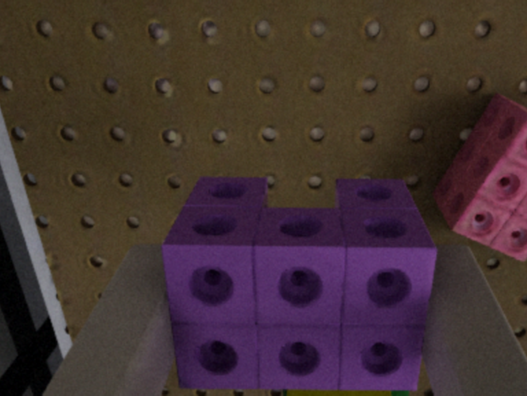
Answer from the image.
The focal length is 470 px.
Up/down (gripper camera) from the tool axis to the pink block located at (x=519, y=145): Up
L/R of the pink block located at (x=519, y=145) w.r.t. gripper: Right
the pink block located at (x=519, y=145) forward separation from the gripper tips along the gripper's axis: 8 centimetres
